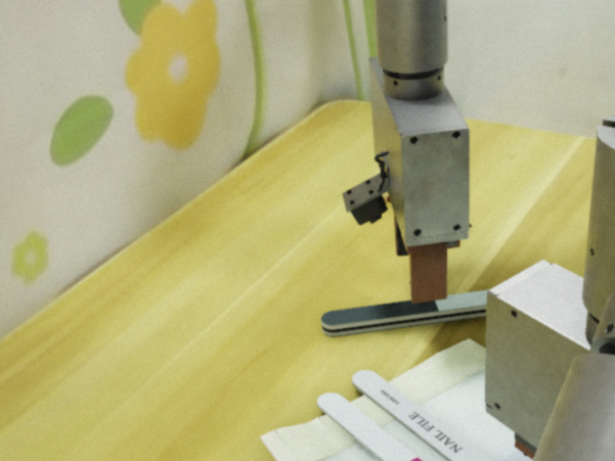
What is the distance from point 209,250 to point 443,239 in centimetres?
29.4

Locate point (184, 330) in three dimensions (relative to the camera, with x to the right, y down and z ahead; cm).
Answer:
(-10.0, 8.2, 71.3)

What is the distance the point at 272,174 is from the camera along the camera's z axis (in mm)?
935

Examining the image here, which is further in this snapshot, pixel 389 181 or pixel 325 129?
pixel 325 129

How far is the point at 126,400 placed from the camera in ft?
2.121

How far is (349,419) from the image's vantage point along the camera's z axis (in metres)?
0.590

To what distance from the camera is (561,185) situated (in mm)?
856

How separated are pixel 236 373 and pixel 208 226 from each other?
0.228m

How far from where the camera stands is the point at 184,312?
0.734 m

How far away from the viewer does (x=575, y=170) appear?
0.879 metres

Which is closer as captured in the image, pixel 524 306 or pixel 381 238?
pixel 524 306

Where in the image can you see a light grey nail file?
[451, 442]

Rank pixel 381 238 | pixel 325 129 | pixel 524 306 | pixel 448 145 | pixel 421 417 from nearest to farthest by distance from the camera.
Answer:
1. pixel 524 306
2. pixel 448 145
3. pixel 421 417
4. pixel 381 238
5. pixel 325 129

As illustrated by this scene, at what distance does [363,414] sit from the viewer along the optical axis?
595 mm

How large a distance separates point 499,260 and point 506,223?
0.204 feet

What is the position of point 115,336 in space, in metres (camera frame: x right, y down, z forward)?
(-0.157, 0.087, 0.715)

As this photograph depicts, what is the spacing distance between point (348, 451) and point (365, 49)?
610 millimetres

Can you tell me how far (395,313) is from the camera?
684 mm
